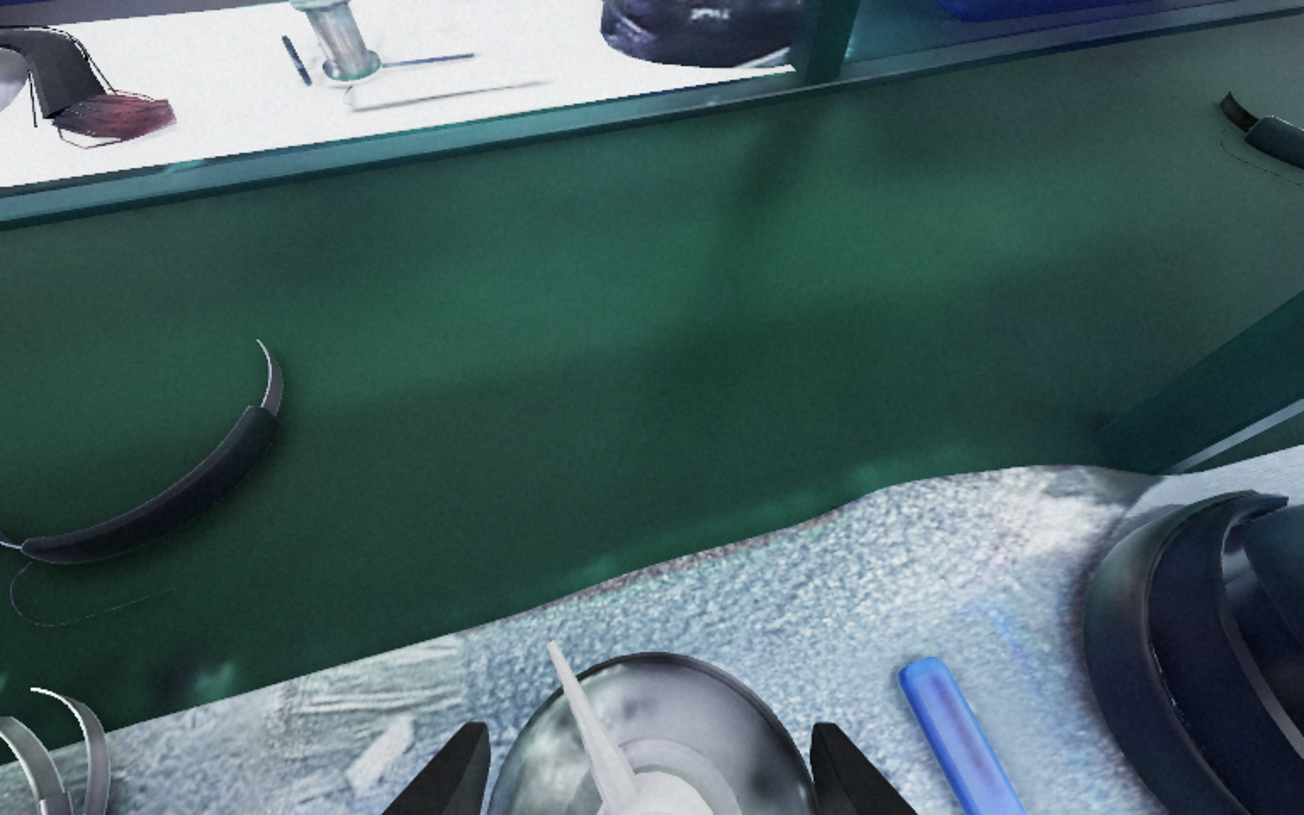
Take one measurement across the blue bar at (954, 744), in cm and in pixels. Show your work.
True size ≈ 2.5 cm
Edges: (934, 756), (982, 730)
Apparent size = √((982 − 934)² + (756 − 730)²) = 55 px
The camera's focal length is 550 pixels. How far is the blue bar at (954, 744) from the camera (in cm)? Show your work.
Depth = focal length × true size / apparent size = 550 × 2.5 / 55 = 25.0 cm
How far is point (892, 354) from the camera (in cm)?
38.4
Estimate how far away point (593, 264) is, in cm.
43.0
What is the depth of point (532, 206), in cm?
46.6
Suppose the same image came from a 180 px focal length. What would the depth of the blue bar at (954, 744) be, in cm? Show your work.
Depth = focal length × true size / apparent size = 180 × 2.5 / 55 = 8.2 cm
